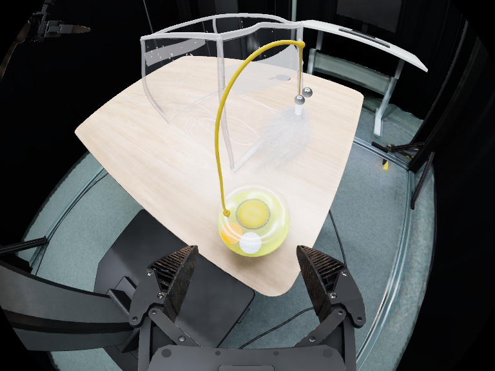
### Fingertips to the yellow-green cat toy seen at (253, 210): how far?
The straight-line distance between the gripper tips and the yellow-green cat toy seen at (253, 210) is 1.3 in.

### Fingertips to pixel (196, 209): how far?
The straight-line distance between the gripper tips and pixel (196, 209) is 4.7 in.

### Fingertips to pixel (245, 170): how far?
The straight-line distance between the gripper tips and pixel (245, 170) is 5.8 in.

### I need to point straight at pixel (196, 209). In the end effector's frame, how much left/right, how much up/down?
The in-plane displacement from the gripper axis to pixel (196, 209) amounts to 3.0 in to the left and 0.4 in down.

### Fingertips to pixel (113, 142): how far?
The straight-line distance between the gripper tips and pixel (113, 142) is 16.6 in.

